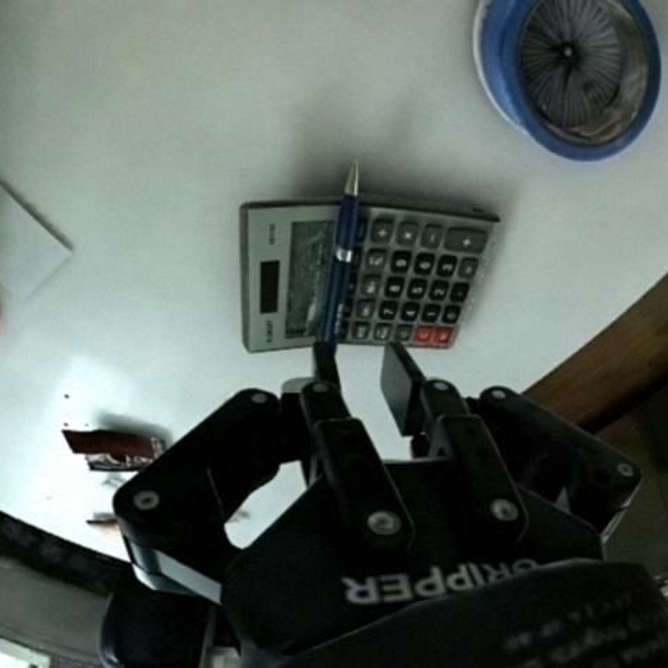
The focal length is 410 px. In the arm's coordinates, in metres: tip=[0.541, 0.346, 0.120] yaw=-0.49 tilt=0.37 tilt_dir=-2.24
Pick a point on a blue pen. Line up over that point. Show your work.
Blue pen: pixel (333, 302)
Where the gripper would land: (347, 270)
Offset right in the image ≈ -0.006 m
Offset up in the image ≈ -0.021 m
Image right, in the arm's axes = (cos(yaw), sin(yaw)) = (cos(-0.49), sin(-0.49)) = (0.882, -0.471)
Image up, in the arm's axes = (-sin(yaw), cos(yaw)) = (0.471, 0.882)
Move = offset right * image right + offset up * image up = -0.006 * (0.882, -0.471) + (-0.021) * (0.471, 0.882) = (-0.015, -0.016) m
Target = tip + move = (0.541, 0.346) + (-0.015, -0.016) = (0.526, 0.330) m
Length of the move = sqrt((-0.015)^2 + (-0.016)^2) = 0.022 m
Already lined up (within 0.02 m)? 0.022 >= 0.02, so no
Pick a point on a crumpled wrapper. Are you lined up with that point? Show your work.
Crumpled wrapper: pixel (114, 447)
Where the gripper would land: (347, 270)
Offset right in the image ≈ -0.202 m
Offset up in the image ≈ -0.230 m
Image right, in the arm's axes = (cos(yaw), sin(yaw)) = (cos(-0.49), sin(-0.49)) = (0.882, -0.471)
Image up, in the arm's axes = (-sin(yaw), cos(yaw)) = (0.471, 0.882)
Move = offset right * image right + offset up * image up = -0.202 * (0.882, -0.471) + (-0.230) * (0.471, 0.882) = (-0.286, -0.108) m
Target = tip + move = (0.541, 0.346) + (-0.286, -0.108) = (0.255, 0.238) m
Length of the move = sqrt((-0.286)^2 + (-0.108)^2) = 0.306 m
Lined up (within 0.02 m)? 0.306 >= 0.02, so no
